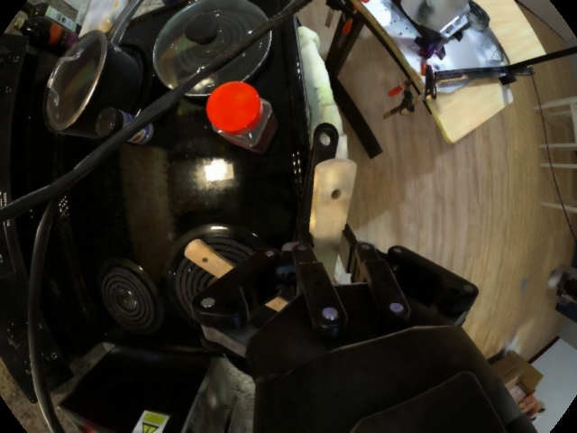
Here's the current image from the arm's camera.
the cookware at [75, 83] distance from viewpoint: 20.0 cm
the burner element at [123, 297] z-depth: 39.1 cm
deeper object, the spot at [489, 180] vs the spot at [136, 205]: the spot at [489, 180]
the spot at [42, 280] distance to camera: 29.9 cm
